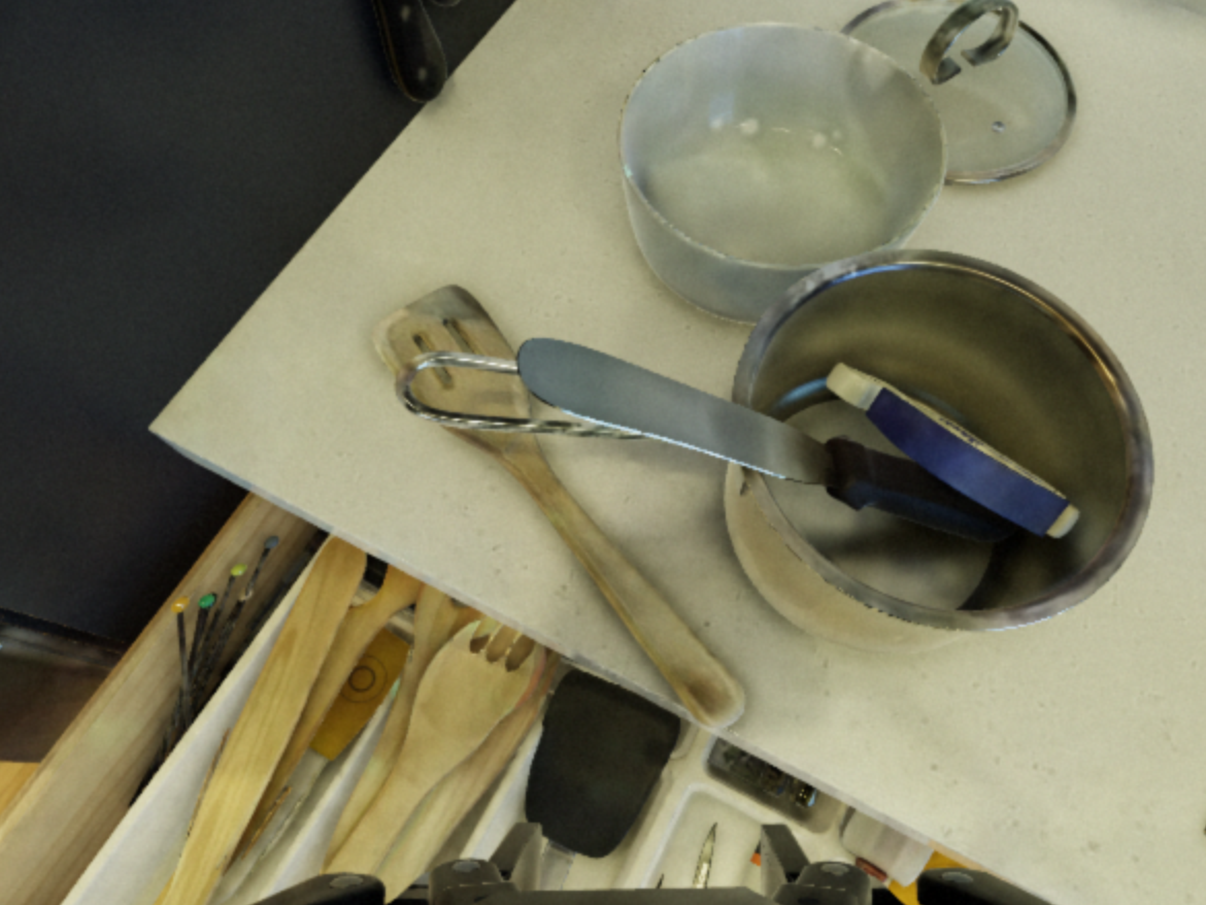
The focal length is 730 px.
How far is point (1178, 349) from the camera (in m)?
0.440
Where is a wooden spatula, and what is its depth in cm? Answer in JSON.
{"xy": [223, 800], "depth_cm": 45.0}
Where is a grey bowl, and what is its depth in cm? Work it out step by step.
Location: (714, 137)
Endpoints: (633, 227), (915, 80)
Size in the image = √((915 - 633)² + (227 - 80)²) = 318 px
Physical size ≈ 18.8 cm
Depth = focal length · physical size / size in the image = 730 · 18.8 / 318 = 43.2 cm
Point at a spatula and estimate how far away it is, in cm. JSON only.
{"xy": [588, 386], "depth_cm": 24.7}
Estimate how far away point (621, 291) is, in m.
0.442
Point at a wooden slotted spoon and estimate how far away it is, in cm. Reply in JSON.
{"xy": [666, 627], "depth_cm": 35.9}
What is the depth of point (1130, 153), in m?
0.495
